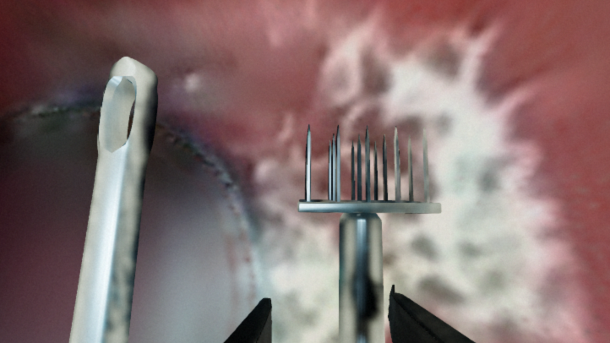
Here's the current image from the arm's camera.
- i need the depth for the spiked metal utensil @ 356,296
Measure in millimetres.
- 82 mm.
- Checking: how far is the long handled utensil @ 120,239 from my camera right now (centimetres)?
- 8.6 cm.
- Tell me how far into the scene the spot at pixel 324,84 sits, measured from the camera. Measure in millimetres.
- 115 mm.
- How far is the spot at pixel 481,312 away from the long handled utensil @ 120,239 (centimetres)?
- 15.5 cm.
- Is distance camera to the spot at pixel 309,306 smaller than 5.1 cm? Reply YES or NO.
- NO.
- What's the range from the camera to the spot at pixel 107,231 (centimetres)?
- 8.5 cm.
